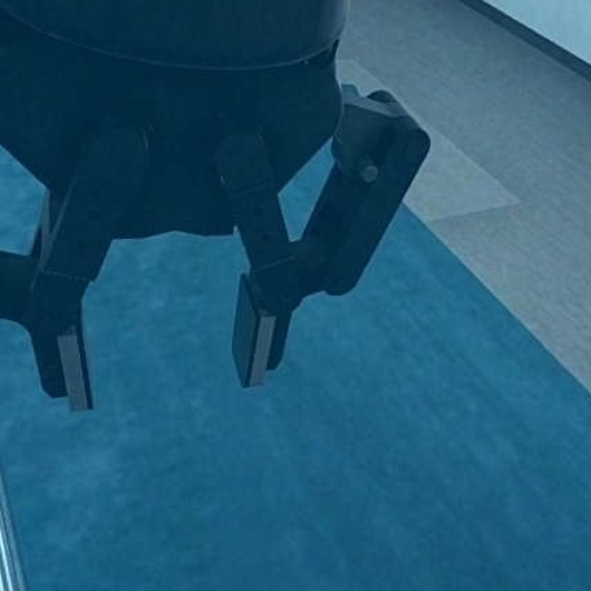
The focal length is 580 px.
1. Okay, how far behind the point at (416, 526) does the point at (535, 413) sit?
8 centimetres.
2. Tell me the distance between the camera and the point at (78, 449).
35 centimetres.
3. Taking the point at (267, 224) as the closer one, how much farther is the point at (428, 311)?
33 centimetres.
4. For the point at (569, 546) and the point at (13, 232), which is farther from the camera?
The point at (13, 232).
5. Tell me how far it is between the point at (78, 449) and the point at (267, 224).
26 centimetres.
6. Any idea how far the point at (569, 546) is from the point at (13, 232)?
47 centimetres.
